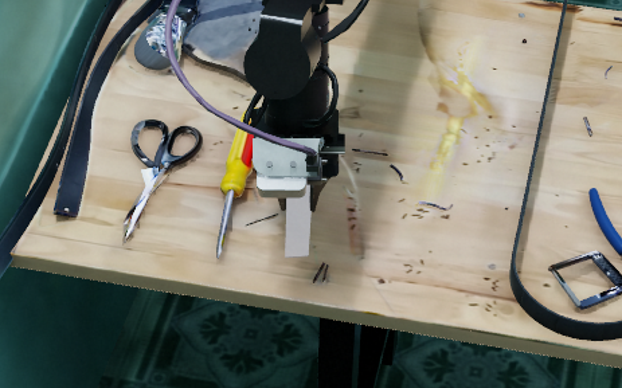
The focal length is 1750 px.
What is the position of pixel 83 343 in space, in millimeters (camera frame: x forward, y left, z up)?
(2101, 274, -180)

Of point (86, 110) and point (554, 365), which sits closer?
point (86, 110)

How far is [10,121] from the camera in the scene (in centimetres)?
169.2

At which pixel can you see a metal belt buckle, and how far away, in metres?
(605, 296), 1.589 metres

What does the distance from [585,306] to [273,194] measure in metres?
0.312

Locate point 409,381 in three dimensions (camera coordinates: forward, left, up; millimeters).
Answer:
(2217, -124, -238)

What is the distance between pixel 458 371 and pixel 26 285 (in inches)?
25.23

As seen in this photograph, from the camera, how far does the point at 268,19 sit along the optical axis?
56.41 inches

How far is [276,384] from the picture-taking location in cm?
221.0

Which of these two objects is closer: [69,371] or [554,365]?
[69,371]

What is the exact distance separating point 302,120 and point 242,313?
0.794m

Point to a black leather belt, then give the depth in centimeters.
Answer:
(527, 302), 157.5 centimeters

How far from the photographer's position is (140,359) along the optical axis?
223.5 centimetres

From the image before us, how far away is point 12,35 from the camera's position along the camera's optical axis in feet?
5.430

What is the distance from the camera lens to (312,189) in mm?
1596

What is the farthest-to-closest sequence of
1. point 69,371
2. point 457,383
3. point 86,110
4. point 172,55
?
point 457,383 → point 69,371 → point 86,110 → point 172,55

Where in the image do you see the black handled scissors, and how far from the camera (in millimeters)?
(135, 212), 1655 millimeters

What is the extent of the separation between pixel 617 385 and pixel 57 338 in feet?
2.361

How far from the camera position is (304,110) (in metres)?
1.532

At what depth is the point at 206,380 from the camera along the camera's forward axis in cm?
221.2
